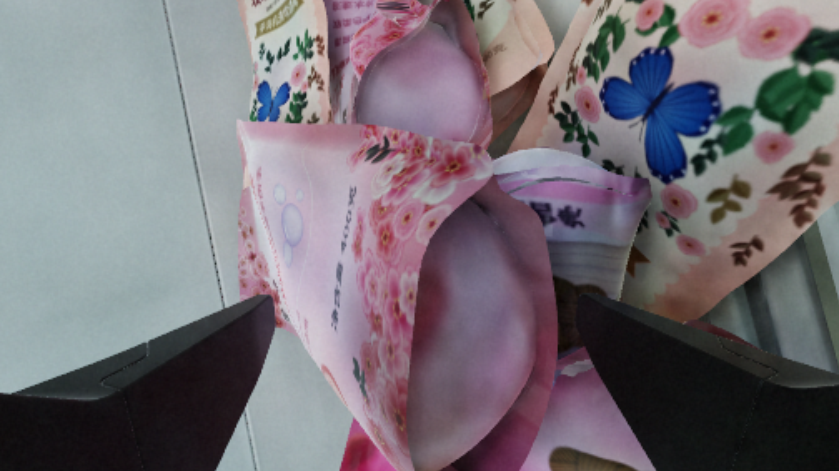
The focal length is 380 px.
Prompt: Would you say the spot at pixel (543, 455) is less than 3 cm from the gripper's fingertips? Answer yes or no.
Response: No.

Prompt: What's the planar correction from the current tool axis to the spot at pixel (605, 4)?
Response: 6.0 cm to the right, 8.8 cm up.

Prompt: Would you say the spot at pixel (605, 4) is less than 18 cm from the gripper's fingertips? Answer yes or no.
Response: Yes.

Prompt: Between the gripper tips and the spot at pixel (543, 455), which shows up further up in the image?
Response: The gripper tips.

